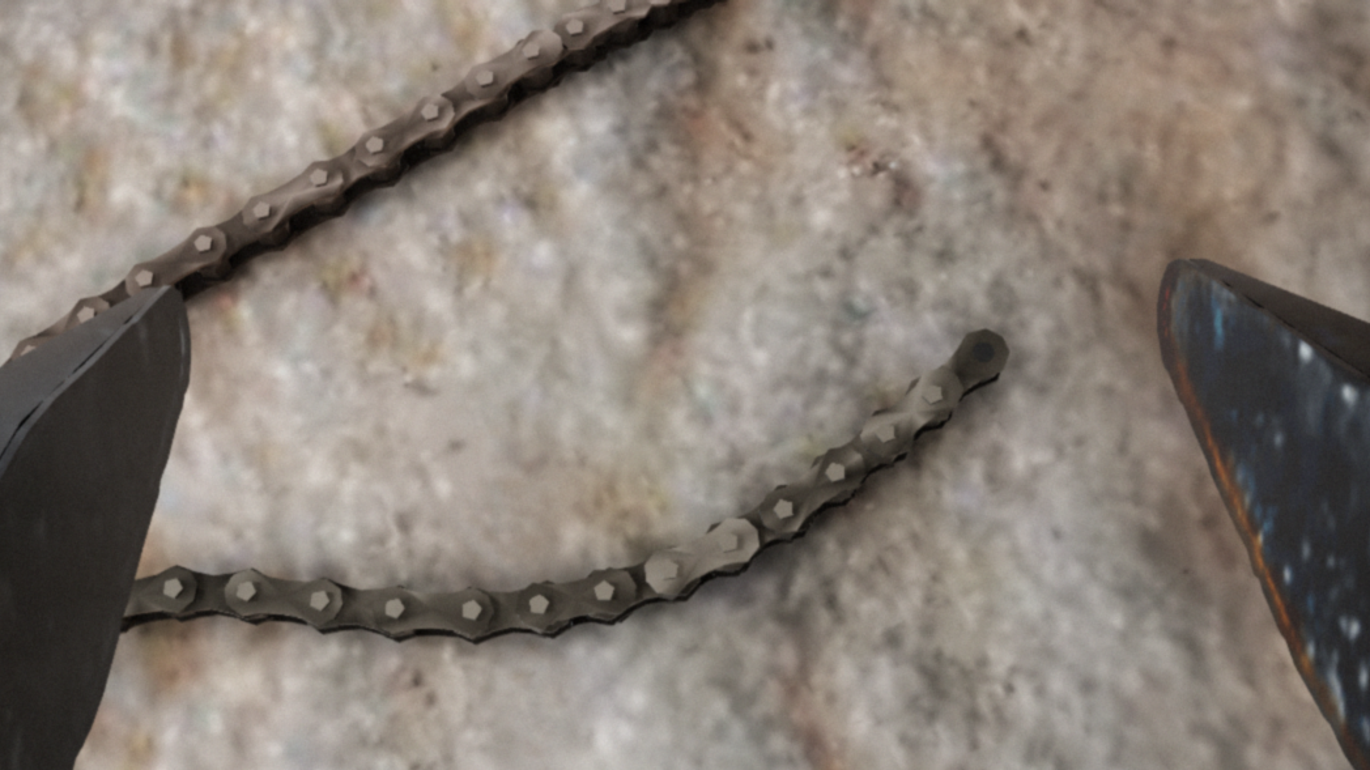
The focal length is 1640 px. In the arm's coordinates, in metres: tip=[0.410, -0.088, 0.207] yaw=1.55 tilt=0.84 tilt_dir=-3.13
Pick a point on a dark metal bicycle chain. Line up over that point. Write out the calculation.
Dark metal bicycle chain: pixel (190, 596)
Where the gripper would land: (677, 651)
Offset right in the image ≈ -0.083 m
Offset up in the image ≈ 0.009 m
Image right, in the arm's axes = (cos(yaw), sin(yaw)) = (cos(1.55), sin(1.55)) = (0.021, 1.000)
Image up, in the arm's axes = (-sin(yaw), cos(yaw)) = (-1.000, 0.021)
Move = offset right · image right + offset up · image up = -0.083 · (0.021, 1.000) + 0.009 · (-1.000, 0.021) = (-0.011, -0.083) m
New position = tip + move = (0.410, -0.088) + (-0.011, -0.083) = (0.399, -0.171) m
Distance to move = √((-0.011)² + (-0.083)²) = 0.084 m
Lined up to begin with (within 0.02 m)? 0.084 ≥ 0.02, so no
